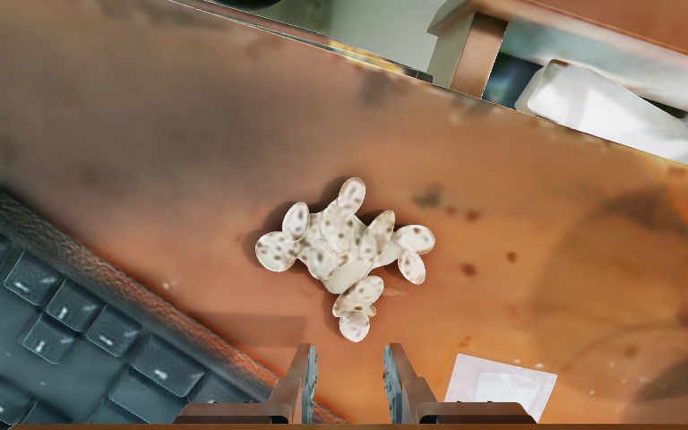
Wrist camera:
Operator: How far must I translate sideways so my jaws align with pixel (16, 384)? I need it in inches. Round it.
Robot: left 6 inches
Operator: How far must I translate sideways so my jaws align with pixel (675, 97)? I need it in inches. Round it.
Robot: right 8 inches
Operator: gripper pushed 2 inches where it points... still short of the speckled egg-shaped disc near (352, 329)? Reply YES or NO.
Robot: NO
